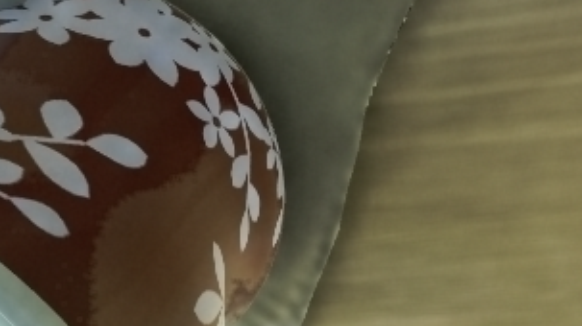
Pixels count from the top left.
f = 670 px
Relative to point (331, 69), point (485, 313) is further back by 24 mm.
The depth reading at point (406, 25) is 142 mm.
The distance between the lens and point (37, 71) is 92 mm.
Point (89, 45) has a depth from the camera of 106 mm.
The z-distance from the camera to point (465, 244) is 160 mm.
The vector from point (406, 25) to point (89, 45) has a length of 67 mm.
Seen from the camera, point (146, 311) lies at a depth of 75 mm.
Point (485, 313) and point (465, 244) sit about 20 mm from each other.
